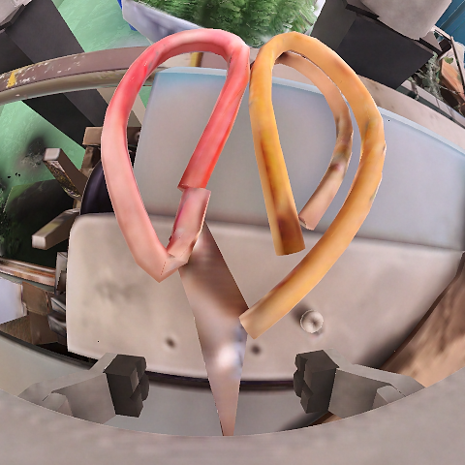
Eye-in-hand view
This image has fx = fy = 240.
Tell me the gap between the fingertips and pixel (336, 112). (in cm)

12

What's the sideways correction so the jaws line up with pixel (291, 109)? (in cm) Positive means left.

-3

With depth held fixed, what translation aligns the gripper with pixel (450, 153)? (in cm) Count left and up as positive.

[-16, +11]

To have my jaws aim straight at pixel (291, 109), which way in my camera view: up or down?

up

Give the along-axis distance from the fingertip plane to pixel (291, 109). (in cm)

2

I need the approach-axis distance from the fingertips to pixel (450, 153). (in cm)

2

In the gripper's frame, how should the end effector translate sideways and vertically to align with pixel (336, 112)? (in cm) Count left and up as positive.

[-5, +11]

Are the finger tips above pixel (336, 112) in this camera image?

no

